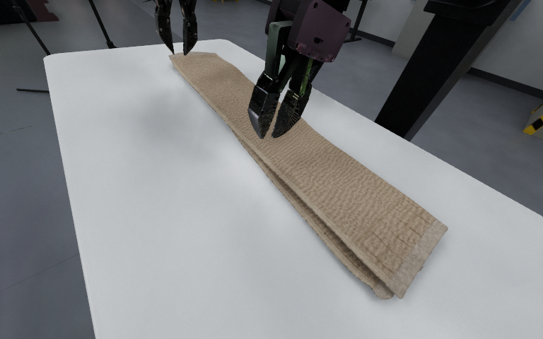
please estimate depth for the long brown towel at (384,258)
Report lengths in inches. 9.6
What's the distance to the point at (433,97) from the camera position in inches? 28.4
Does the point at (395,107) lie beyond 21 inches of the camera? Yes.
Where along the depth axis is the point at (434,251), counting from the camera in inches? 10.8
